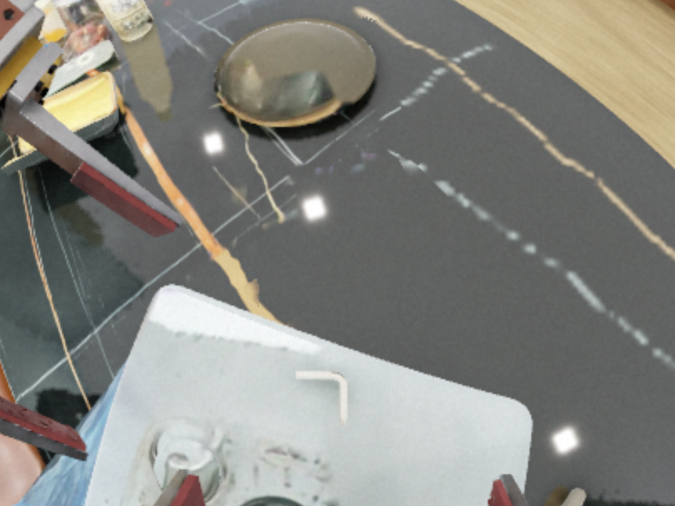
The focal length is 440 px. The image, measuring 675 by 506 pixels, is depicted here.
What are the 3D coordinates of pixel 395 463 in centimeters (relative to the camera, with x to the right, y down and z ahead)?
(2.2, 8.4, 16.2)

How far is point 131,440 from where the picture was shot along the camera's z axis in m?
0.18

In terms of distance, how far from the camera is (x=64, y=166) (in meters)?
0.14

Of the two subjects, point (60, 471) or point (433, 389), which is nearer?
point (433, 389)

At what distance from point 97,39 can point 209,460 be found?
0.70m

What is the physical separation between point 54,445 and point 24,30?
0.443ft

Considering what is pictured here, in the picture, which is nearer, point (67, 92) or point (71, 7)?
point (67, 92)

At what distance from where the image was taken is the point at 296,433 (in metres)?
0.17

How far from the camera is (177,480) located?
0.11m

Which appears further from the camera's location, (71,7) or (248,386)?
(71,7)

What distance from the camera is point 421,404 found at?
178 mm

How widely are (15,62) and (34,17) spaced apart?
0.02m

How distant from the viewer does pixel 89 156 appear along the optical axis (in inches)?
5.29

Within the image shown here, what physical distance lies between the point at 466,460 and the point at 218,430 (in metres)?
0.10

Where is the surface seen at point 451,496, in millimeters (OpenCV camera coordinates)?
(44, 98, 154)

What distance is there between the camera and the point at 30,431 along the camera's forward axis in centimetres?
11.2

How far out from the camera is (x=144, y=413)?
18.1cm
